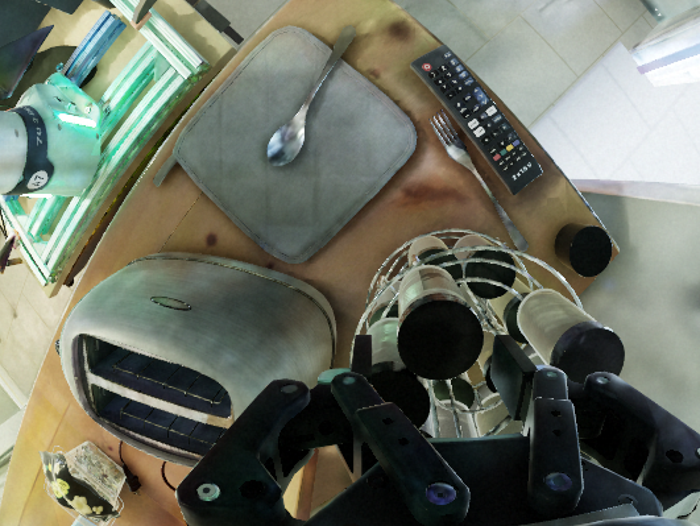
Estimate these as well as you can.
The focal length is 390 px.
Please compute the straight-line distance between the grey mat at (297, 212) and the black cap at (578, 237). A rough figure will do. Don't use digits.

twelve inches

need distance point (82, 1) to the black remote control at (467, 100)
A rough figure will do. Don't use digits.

twenty-eight inches

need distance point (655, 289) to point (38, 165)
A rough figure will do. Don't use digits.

thirty inches

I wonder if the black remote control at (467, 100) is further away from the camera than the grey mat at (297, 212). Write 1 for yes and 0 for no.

0

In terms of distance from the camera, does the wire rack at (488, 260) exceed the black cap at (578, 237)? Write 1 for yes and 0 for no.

0

